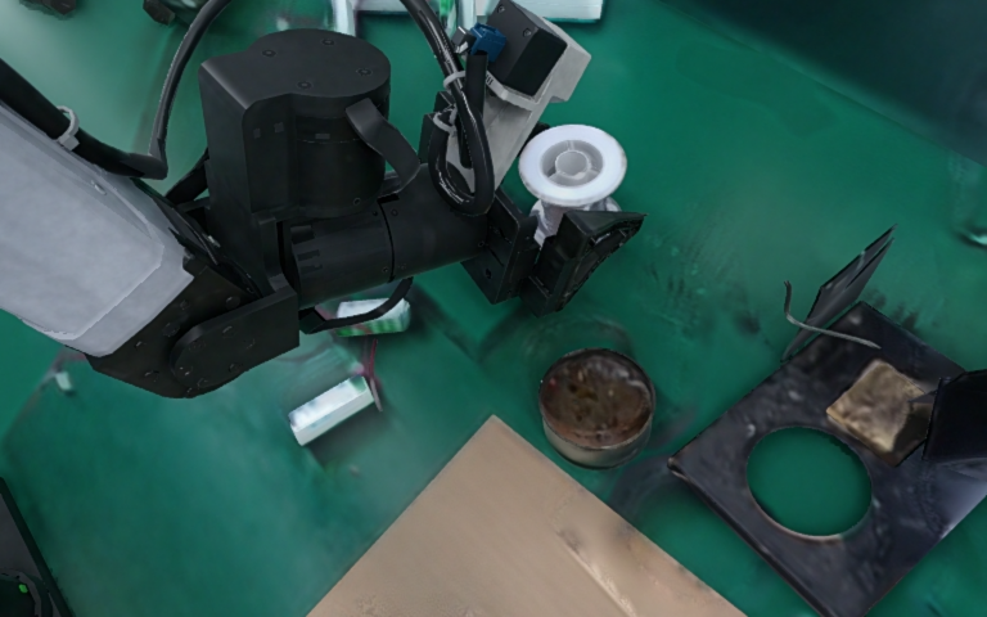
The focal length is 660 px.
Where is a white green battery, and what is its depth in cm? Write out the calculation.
Position in the image: (359, 392)
Edge pixels: (293, 431), (368, 388)
Size in the image = √((368 - 293)² + (431 - 388)²) = 86 px
Actual size ≈ 5.0 cm
Distance = focal length · actual size / size in the image = 660 · 5.0 / 86 = 38.4 cm
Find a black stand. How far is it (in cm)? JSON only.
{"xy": [717, 462], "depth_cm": 35.4}
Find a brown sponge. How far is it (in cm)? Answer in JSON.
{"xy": [873, 413], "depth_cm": 35.9}
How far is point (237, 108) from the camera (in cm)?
23.8
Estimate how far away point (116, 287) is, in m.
0.229
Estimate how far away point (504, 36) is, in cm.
29.4
